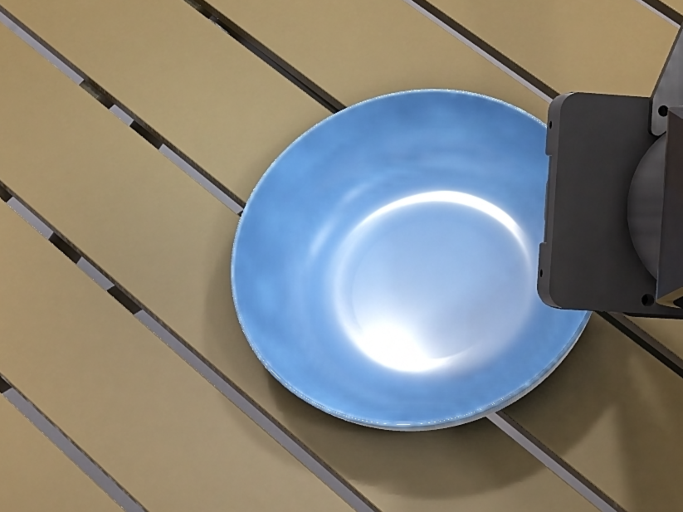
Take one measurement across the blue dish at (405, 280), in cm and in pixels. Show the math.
Real size ≈ 12.7 cm
Edge pixels: (362, 101), (442, 428)
Apparent size = sqrt((442 - 362)^2 + (428 - 101)^2) = 337 px
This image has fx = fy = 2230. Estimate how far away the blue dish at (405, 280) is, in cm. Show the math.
Depth = focal length * real size / apparent size = 2230 * 12.7 / 337 = 84.0 cm
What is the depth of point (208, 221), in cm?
84.8
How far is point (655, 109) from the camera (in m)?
0.67
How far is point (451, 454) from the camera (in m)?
0.78
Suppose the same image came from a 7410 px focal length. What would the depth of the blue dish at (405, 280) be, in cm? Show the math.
Depth = focal length * real size / apparent size = 7410 * 12.7 / 337 = 279.2 cm
